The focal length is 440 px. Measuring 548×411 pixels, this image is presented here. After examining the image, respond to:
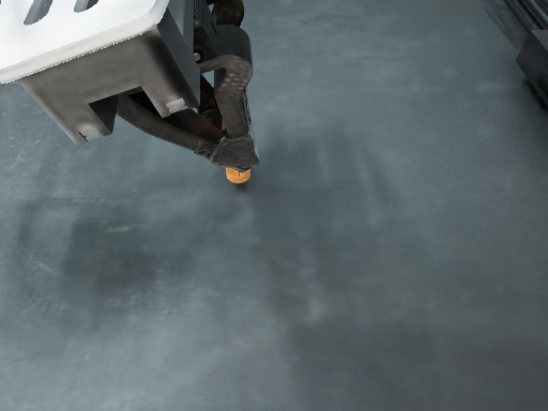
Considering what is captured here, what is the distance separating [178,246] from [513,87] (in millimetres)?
255

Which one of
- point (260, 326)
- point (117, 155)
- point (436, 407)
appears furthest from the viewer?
point (117, 155)

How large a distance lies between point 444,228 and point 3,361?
0.21m

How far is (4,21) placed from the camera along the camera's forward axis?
11.4 centimetres

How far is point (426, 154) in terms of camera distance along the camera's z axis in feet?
0.87

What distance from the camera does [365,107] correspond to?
0.966 feet

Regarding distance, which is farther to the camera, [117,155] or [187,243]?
[117,155]

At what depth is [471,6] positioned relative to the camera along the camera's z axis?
1.269 ft

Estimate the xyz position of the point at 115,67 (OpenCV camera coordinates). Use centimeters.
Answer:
(-3.6, -3.1, 10.1)

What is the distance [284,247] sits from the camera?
221 millimetres

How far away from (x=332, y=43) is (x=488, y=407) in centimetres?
27.0

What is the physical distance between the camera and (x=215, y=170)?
25.5 cm

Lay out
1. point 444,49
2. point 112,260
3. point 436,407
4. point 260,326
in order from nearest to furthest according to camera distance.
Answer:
point 436,407 → point 260,326 → point 112,260 → point 444,49

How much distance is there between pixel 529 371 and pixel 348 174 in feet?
0.42

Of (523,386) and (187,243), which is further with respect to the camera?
(187,243)

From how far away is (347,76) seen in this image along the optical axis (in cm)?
31.7

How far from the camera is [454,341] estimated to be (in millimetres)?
191

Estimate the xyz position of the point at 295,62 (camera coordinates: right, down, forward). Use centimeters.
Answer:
(1.6, -10.5, 32.8)

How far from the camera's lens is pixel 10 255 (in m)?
0.22

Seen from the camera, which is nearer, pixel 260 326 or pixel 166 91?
pixel 166 91

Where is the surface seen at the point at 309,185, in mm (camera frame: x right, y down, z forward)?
(20, -11, 248)

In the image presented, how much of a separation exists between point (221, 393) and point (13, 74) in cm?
13.4
